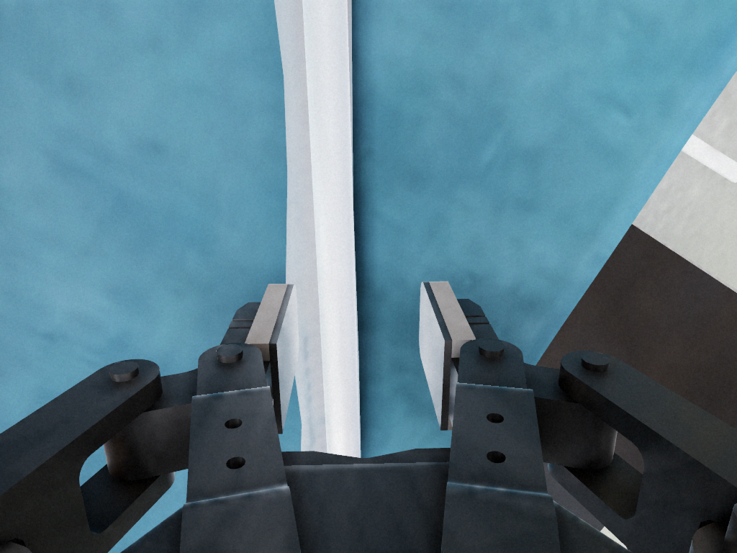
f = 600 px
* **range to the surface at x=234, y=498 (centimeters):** 6.8
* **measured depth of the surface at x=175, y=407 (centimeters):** 10.8
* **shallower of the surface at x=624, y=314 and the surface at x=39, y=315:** surface at x=39, y=315
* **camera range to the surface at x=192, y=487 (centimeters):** 7.3
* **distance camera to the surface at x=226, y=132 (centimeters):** 17.0
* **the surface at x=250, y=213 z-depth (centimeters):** 18.0
